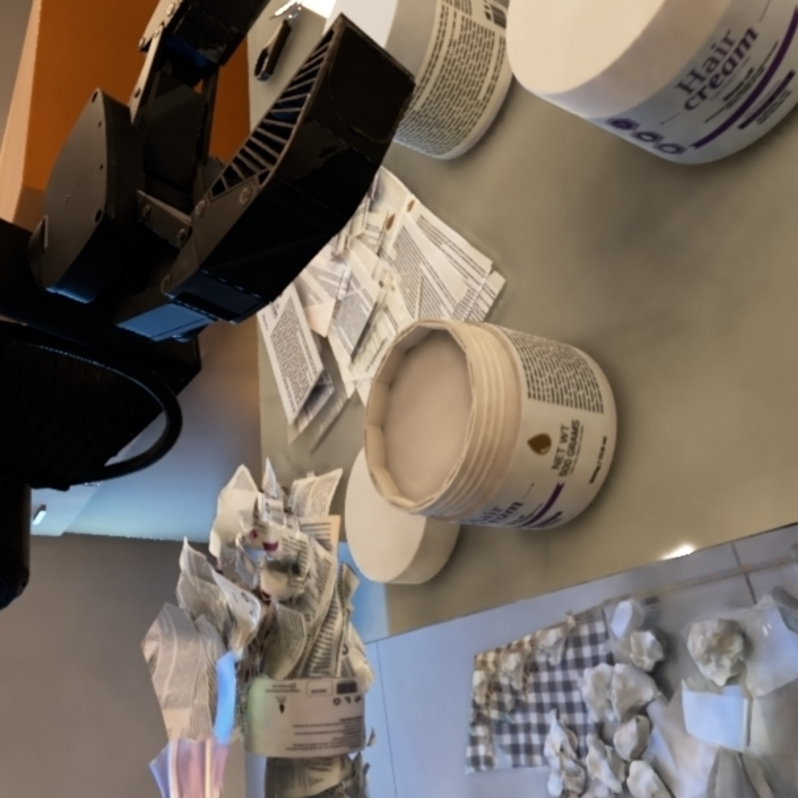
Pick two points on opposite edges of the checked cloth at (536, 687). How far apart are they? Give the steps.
Actual size ≈ 23.3 cm
Opposite edges: (531, 634), (544, 766)
Size in pixels = sqrt((544 - 531)^2 + (766 - 634)^2) = 133 px
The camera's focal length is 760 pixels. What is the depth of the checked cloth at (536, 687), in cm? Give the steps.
Depth = focal length * actual size / size in pixels = 760 * 23.3 / 133 = 133.1 cm
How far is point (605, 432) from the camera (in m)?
0.363
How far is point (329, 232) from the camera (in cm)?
20.6
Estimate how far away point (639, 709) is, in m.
1.224
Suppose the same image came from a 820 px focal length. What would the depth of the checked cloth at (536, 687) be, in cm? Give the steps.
Depth = focal length * actual size / size in pixels = 820 * 23.3 / 133 = 143.7 cm
